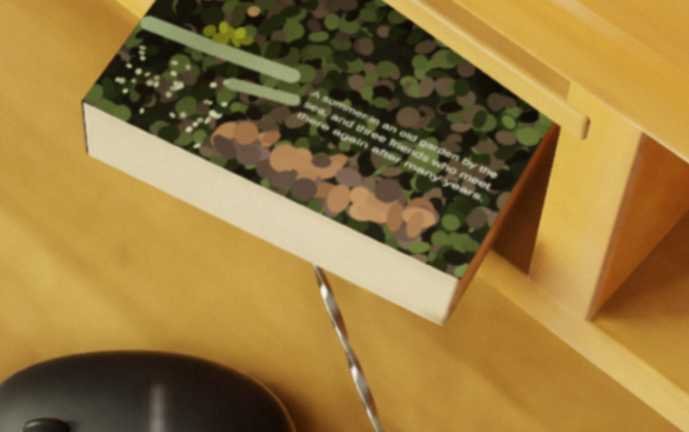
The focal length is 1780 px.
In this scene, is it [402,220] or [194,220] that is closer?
[402,220]

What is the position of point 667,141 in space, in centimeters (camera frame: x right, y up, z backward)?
(4.2, 1.0, -23.4)

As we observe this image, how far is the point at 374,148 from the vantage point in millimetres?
424

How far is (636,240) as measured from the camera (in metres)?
0.419

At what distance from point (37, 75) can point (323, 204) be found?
0.868 ft

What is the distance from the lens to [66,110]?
0.646m

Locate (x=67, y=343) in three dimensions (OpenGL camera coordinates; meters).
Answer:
(-0.094, -0.043, -0.603)

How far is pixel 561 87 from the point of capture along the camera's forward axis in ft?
1.203

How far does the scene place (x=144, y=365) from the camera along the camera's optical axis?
1.880 ft

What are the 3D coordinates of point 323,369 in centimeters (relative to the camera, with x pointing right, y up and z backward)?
(-0.7, -5.1, -59.9)

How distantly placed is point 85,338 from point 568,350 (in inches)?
6.38

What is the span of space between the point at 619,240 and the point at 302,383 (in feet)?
0.703

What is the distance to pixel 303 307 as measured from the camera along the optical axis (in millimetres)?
609

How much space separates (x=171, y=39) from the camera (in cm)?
43.9

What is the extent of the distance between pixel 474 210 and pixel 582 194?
34 mm

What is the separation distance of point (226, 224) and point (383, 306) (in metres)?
0.063

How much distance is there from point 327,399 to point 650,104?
14.73 inches

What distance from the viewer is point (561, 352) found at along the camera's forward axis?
602mm

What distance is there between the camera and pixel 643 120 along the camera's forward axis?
9.22 inches
